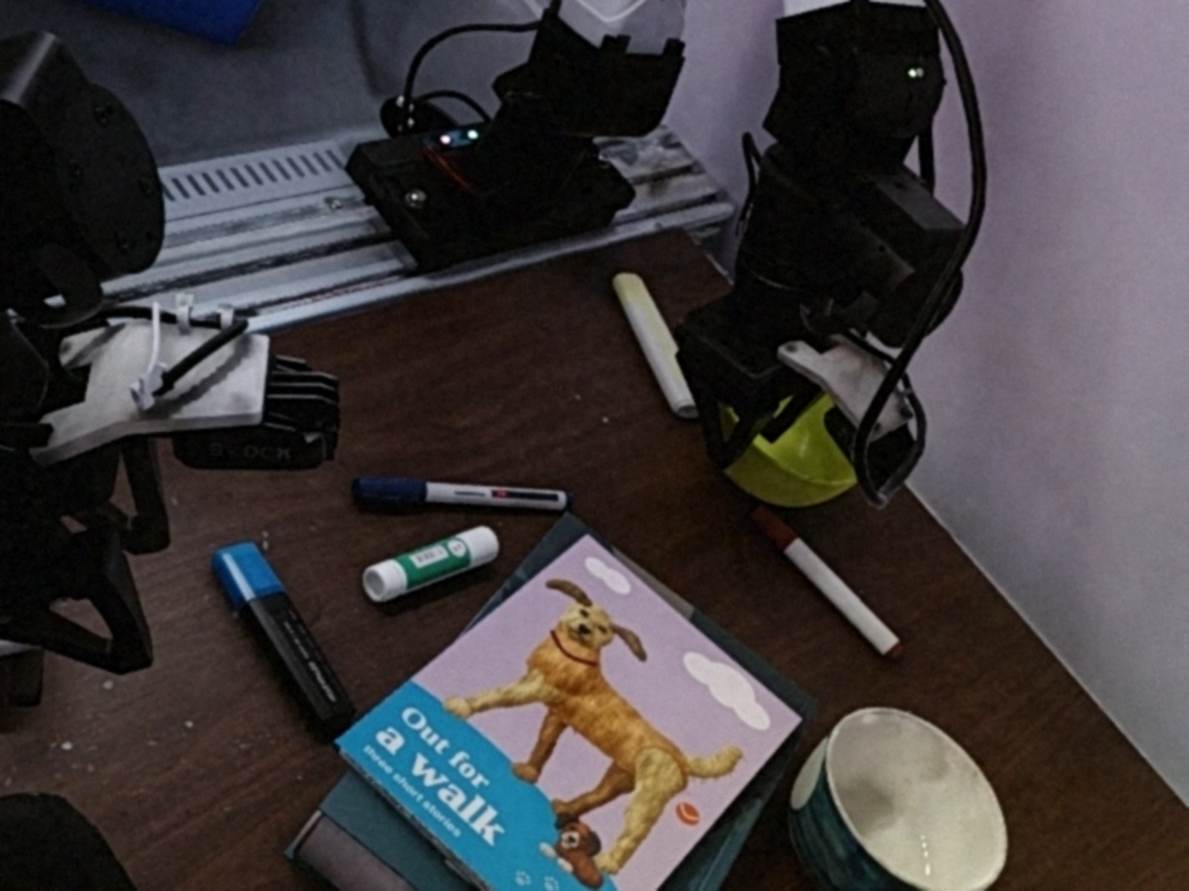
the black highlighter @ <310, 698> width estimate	26 millimeters
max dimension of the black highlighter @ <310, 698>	74 millimeters
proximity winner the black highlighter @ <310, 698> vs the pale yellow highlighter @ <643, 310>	The black highlighter
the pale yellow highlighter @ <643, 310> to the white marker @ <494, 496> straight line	228 millimeters
